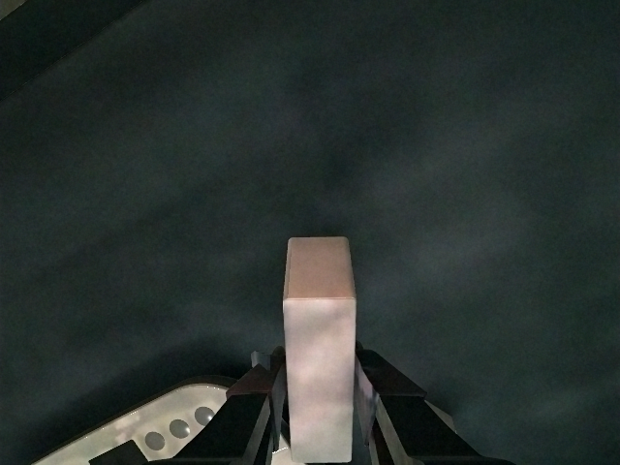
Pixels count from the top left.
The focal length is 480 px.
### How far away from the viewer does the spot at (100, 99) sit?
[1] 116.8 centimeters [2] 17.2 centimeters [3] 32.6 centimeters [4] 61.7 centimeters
2

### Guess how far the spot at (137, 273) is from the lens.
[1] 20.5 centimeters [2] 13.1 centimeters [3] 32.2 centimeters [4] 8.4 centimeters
1

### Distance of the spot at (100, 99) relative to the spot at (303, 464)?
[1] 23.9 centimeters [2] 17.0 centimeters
2

